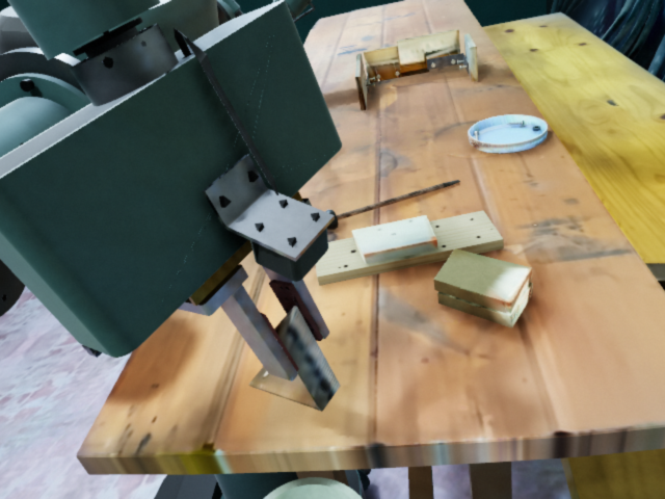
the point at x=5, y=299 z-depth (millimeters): 364
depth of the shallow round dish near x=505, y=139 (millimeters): 702
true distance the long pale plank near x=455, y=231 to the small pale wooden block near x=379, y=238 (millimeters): 75
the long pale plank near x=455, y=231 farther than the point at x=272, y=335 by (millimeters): 270
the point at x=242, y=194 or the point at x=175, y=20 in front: point at x=242, y=194
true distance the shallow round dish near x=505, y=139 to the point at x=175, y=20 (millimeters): 428
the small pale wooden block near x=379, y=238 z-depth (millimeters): 522
